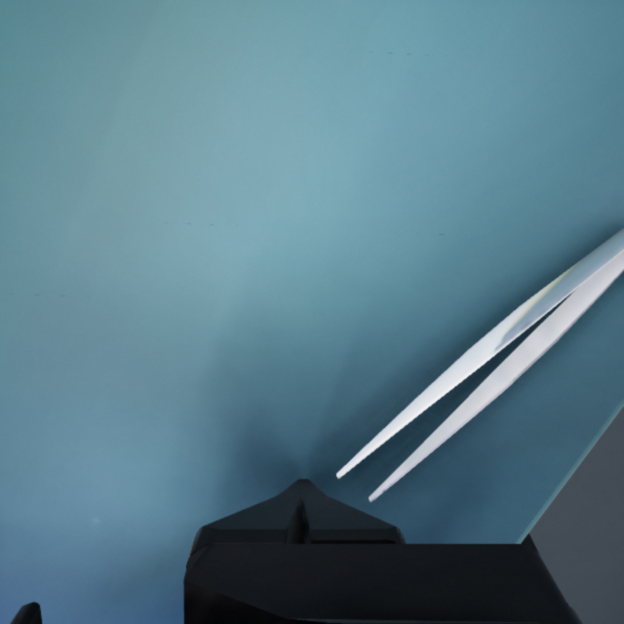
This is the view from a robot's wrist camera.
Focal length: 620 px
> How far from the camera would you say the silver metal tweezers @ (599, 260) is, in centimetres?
17.0 cm
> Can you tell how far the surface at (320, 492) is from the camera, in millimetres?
172 mm
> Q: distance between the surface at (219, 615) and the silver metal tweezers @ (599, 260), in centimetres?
13.1 cm
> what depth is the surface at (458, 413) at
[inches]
7.5 in
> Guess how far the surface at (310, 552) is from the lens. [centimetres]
12.1 cm
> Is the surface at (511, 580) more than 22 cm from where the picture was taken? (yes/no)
no
